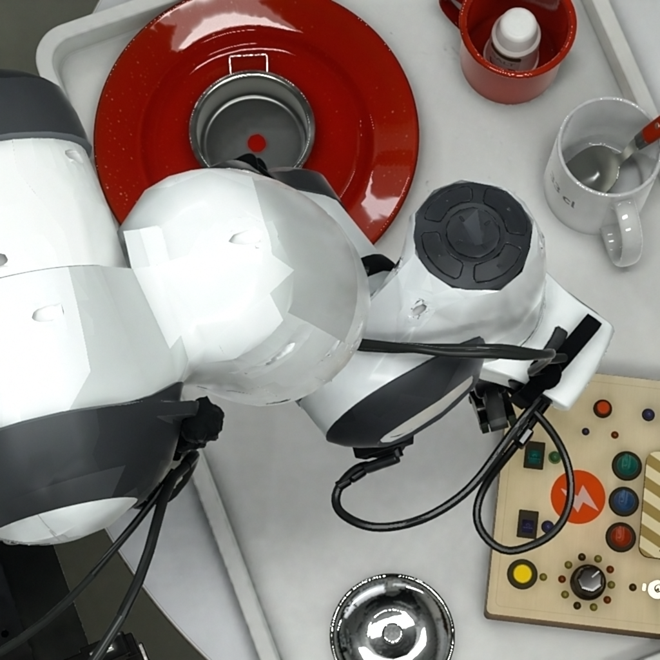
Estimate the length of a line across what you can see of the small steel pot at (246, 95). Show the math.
Real size ≈ 9.4 cm
Edge pixels: (192, 111), (312, 111)
Size in pixels = 312 − 192 = 120 px
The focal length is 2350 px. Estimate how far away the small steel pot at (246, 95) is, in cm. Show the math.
Depth = focal length × real size / size in pixels = 2350 × 9.4 / 120 = 184.1 cm
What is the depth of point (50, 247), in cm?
102.4
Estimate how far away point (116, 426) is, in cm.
101.9
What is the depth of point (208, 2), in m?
1.886
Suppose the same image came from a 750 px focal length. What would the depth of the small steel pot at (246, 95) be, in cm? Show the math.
Depth = focal length × real size / size in pixels = 750 × 9.4 / 120 = 58.8 cm
